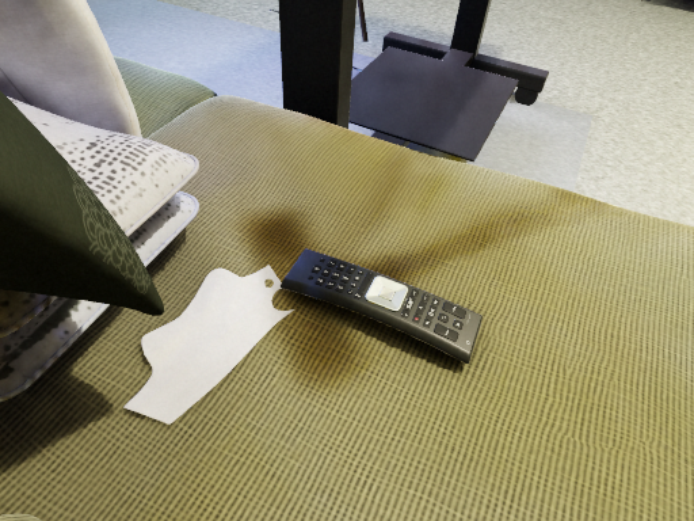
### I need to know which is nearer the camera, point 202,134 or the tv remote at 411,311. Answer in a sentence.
The tv remote at 411,311 is in front.

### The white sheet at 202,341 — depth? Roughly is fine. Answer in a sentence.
I'd say 44 centimetres.

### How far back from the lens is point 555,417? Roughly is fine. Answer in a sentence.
It's 41 centimetres away.

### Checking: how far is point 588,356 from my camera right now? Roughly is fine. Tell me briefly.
Approximately 45 centimetres.

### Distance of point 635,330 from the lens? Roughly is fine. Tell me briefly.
47 centimetres from the camera.

